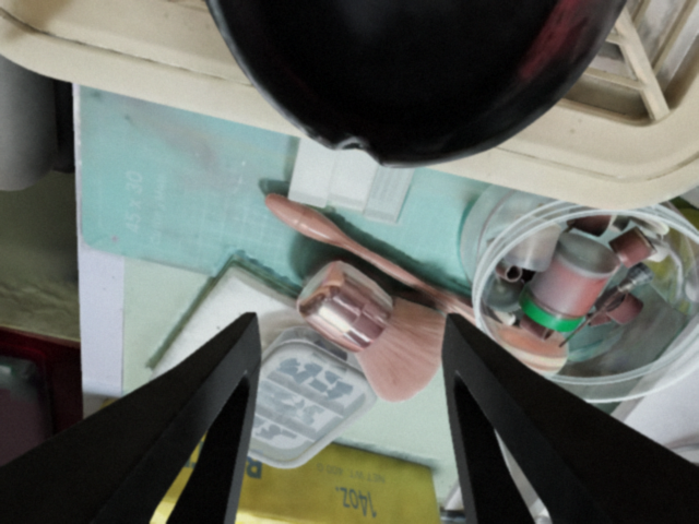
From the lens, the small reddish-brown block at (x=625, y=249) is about 0.203 metres away.
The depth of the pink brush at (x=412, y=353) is 0.229 metres.
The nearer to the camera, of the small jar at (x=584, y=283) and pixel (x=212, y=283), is the small jar at (x=584, y=283).
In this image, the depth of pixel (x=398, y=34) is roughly 0.119 metres.
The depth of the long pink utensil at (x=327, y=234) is 0.227 metres.
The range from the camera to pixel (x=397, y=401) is 0.238 metres.
